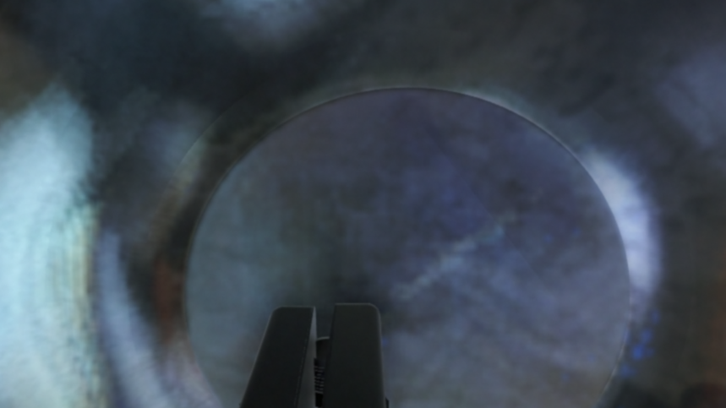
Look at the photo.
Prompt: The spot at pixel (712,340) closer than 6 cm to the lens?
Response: no

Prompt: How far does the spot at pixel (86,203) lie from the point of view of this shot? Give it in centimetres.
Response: 8.3

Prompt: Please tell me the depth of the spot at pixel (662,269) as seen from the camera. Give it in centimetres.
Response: 8.9

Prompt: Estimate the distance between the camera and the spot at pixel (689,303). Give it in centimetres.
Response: 8.9

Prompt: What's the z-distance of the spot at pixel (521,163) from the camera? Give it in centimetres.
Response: 8.6

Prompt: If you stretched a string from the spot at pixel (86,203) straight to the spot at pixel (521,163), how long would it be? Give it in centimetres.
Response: 7.1

